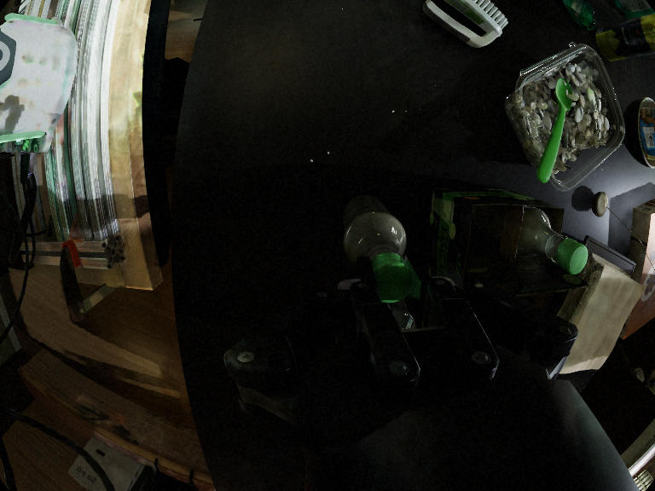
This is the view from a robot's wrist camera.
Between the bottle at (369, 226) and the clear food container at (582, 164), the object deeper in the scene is the clear food container.
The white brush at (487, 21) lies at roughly 0.205 m from the camera.
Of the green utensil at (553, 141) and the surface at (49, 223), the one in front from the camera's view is the green utensil at (553, 141).
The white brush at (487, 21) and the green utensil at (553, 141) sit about 0.156 m from each other.
